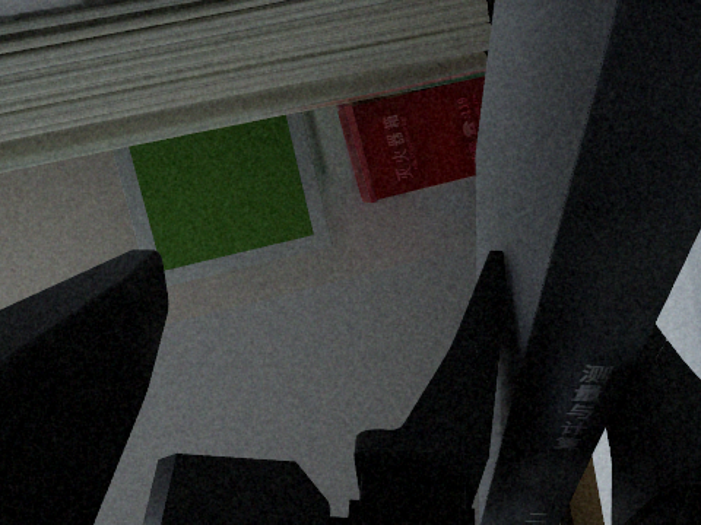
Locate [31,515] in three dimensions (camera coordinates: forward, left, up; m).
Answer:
(0.077, 0.033, -0.026)

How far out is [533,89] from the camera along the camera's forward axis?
0.171m

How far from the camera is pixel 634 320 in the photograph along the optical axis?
14.8 centimetres

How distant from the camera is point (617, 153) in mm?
116

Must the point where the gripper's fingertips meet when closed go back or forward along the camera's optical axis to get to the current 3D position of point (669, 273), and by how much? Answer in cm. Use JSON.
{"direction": "forward", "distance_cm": 2.6}

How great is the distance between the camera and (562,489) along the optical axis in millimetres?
210

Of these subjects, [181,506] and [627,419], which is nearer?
[181,506]

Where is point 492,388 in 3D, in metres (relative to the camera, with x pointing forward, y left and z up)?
(0.167, -0.033, -0.029)

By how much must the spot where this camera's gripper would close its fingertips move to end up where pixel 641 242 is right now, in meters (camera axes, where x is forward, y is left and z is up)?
(0.020, -0.037, 0.007)

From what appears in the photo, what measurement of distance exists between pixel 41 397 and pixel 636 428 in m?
0.143

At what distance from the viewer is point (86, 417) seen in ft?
0.287

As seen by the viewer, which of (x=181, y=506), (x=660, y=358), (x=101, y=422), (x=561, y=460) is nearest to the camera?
(x=101, y=422)

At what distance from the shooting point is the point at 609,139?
0.114 meters

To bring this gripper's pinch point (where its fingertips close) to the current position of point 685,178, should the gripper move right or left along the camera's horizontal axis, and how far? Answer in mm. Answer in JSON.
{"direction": "right", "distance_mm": 40}

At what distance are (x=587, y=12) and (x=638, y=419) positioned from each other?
10.1 cm

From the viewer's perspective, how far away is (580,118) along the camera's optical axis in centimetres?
11.7

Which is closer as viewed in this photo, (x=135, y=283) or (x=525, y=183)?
(x=135, y=283)

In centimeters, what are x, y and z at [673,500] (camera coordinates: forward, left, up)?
(16.4, -7.3, -5.4)

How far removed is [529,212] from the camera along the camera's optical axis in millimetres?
167

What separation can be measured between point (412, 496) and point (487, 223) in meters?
0.132

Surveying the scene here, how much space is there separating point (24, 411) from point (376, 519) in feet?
0.357

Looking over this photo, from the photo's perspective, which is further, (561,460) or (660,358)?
(561,460)

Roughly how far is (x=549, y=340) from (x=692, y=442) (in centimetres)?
3.7

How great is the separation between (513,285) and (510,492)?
0.224 feet

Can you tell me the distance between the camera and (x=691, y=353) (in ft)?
1.852

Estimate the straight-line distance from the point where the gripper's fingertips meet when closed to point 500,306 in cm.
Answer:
8.4

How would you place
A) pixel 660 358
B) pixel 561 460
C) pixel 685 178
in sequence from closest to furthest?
1. pixel 685 178
2. pixel 660 358
3. pixel 561 460
